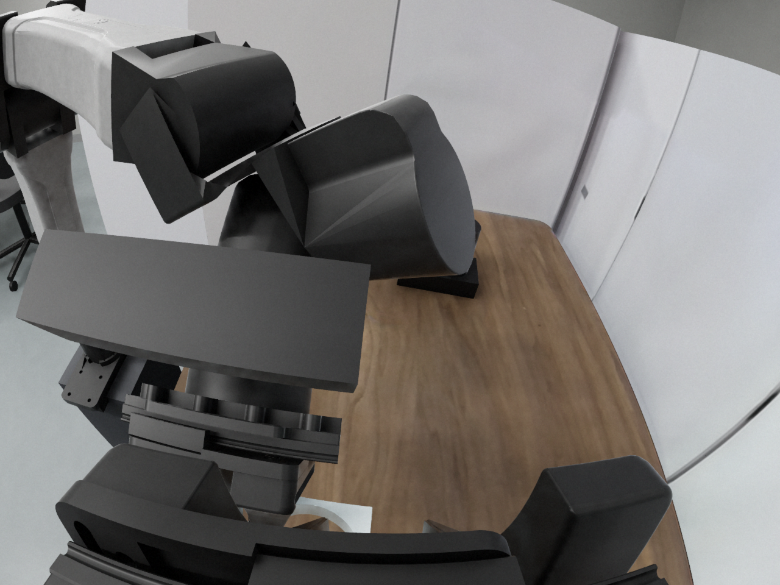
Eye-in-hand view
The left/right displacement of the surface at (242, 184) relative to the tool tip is 6.4 centimetres left.
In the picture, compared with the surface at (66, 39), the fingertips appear lower.
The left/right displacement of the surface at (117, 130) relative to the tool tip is 11.9 centimetres left.
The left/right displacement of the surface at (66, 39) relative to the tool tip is 17.1 centimetres left.
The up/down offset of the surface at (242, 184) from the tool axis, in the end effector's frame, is 13.7 centimetres up.
